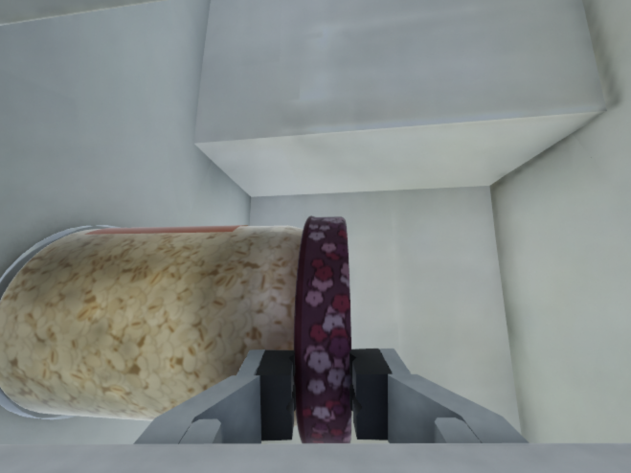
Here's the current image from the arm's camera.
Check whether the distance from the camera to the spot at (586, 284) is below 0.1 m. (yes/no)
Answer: no
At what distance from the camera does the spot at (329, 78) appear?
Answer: 0.257 m
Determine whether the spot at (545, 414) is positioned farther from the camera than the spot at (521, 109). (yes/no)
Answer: yes
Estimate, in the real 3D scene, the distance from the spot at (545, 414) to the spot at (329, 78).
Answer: 0.418 m
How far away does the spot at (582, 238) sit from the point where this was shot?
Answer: 0.241 m
